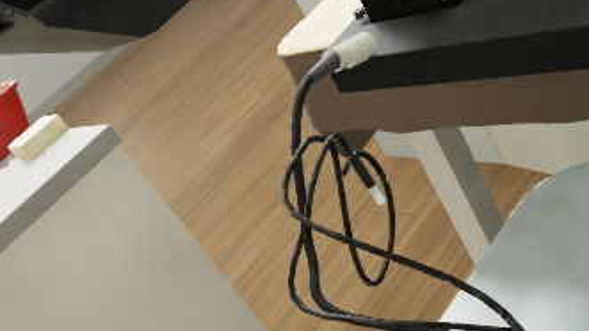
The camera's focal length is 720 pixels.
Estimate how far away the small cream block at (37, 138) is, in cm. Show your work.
Actual size: about 7.1 cm
Opposite edges: (17, 156), (60, 119)
Size in pixels = sqrt((60 - 17)^2 + (156 - 119)^2) = 57 px
Distance = focal length * actual size / size in pixels = 720 * 7.1 / 57 = 89.7 cm
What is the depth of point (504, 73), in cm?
37.9
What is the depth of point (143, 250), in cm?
88.9
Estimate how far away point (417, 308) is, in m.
1.49
